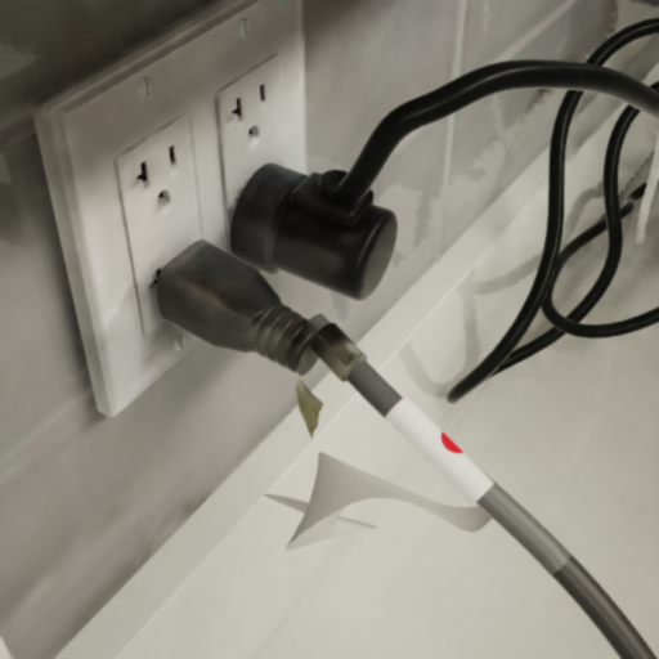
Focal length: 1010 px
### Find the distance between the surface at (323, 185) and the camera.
33 centimeters

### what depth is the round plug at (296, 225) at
34 centimeters

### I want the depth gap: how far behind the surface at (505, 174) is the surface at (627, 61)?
14 centimeters

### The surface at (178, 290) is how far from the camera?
31 centimeters

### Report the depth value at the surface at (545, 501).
57 centimeters

